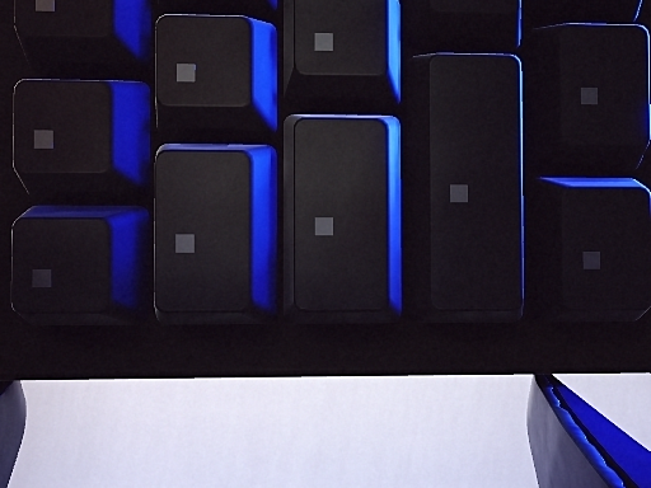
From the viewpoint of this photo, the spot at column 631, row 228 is 9.3 cm away.
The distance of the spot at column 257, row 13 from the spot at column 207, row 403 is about 15.8 cm.
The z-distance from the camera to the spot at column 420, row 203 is 9.5 cm.
